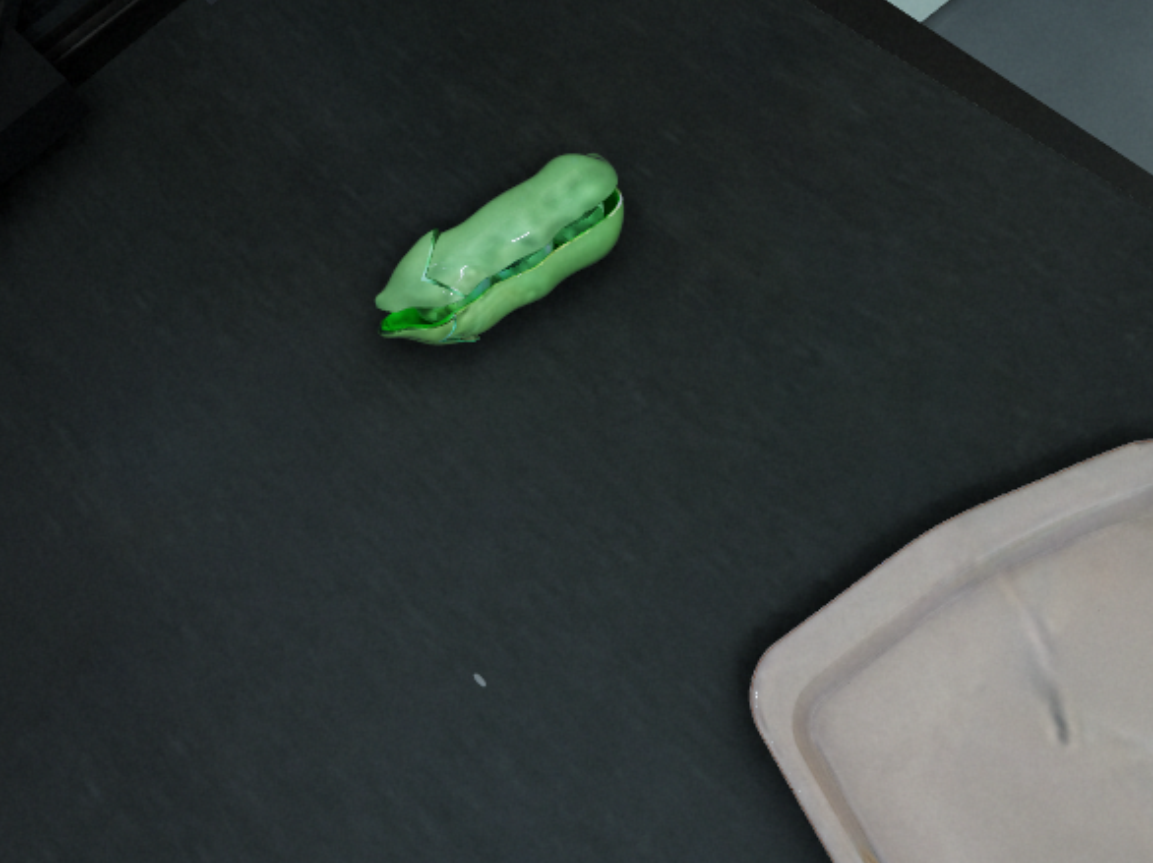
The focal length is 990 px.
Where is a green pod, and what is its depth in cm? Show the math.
Pixel: (486, 307)
Edge pixels: (411, 340), (623, 221)
Size in pixels = √((623 - 411)² + (340 - 221)²) = 243 px
Real size ≈ 7.6 cm
Depth = focal length · real size / size in pixels = 990 · 7.6 / 243 = 31.0 cm
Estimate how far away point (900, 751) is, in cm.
26.7
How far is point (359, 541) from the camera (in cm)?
30.0
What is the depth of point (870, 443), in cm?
29.9
